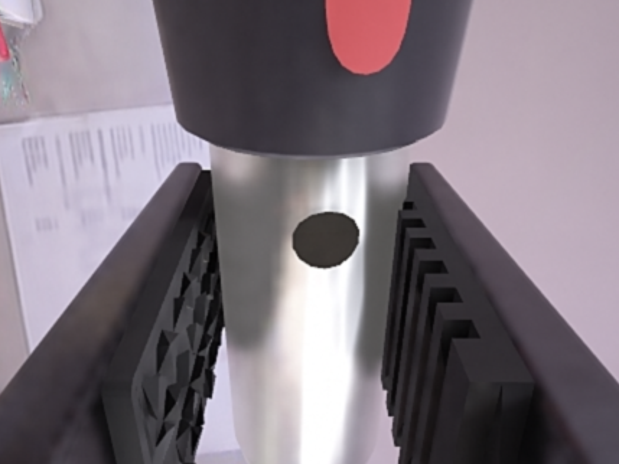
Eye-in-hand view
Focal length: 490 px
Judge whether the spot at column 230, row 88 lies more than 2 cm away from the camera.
Yes
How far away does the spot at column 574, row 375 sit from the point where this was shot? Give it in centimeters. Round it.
3
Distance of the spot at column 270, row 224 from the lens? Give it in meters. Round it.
0.05
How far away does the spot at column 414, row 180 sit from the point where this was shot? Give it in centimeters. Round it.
6
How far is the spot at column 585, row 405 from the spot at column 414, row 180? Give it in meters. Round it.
0.03
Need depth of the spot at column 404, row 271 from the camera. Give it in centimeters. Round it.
5
